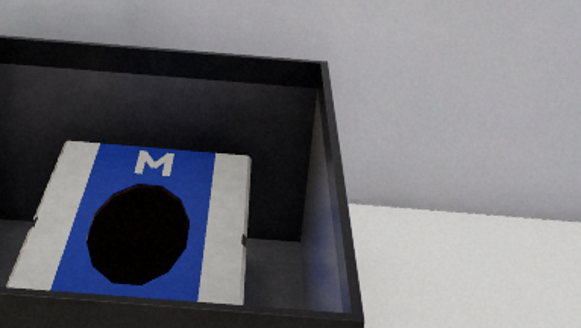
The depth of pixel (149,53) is 431 mm.
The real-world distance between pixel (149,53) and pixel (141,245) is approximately 72 mm.
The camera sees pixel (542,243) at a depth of 497 mm.
